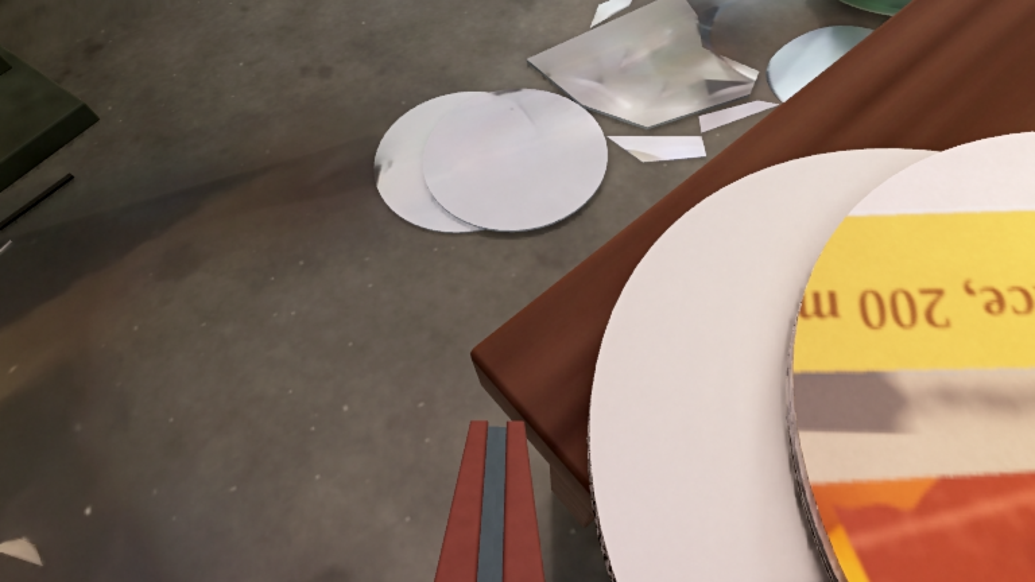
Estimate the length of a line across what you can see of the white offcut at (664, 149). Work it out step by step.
Real size ~ 8.7 cm
Edge pixels: (624, 149), (704, 149)
Apparent size = 704 - 624 = 80 px
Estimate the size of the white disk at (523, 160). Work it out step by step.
Real size ~ 20.3 cm
Edge pixels: (423, 160), (607, 160)
Apparent size = 607 - 423 = 184 px
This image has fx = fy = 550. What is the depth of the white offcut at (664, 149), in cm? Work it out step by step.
Distance = focal length * real size / apparent size = 550 * 8.7 / 80 = 59.8 cm
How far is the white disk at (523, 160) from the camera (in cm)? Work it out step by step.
Distance = focal length * real size / apparent size = 550 * 20.3 / 184 = 60.7 cm
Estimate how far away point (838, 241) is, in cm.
16.1
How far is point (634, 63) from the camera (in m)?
0.667
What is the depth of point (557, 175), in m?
0.590
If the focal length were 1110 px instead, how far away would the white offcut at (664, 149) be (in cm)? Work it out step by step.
Distance = focal length * real size / apparent size = 1110 * 8.7 / 80 = 120.7 cm
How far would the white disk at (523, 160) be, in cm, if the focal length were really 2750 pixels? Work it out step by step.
Distance = focal length * real size / apparent size = 2750 * 20.3 / 184 = 303.4 cm
